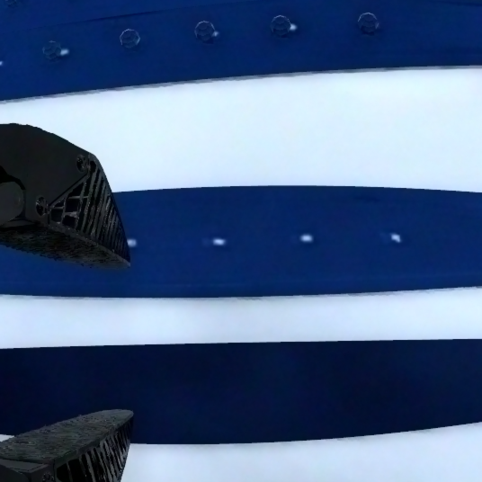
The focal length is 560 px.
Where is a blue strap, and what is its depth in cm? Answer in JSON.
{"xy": [176, 406], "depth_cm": 22.3}
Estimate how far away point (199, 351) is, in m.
0.23
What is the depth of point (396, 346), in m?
0.22
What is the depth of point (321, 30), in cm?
23.2
